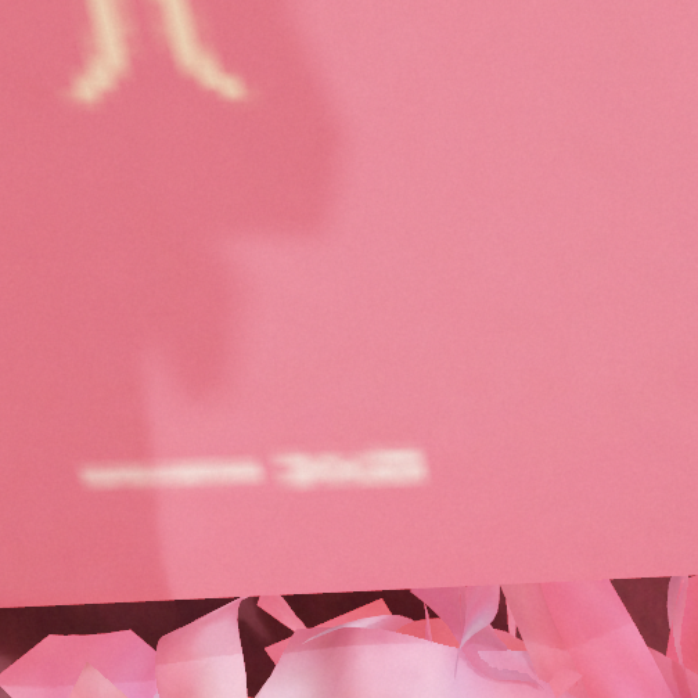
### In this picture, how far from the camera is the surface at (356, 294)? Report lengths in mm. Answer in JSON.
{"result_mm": 146}

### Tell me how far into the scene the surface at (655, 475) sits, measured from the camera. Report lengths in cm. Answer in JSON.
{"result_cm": 15.7}

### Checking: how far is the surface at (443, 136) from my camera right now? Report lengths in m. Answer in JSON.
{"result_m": 0.139}

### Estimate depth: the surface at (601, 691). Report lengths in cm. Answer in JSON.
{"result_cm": 17.9}

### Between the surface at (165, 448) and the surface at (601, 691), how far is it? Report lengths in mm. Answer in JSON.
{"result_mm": 72}

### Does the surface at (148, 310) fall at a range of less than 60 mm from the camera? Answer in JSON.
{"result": false}

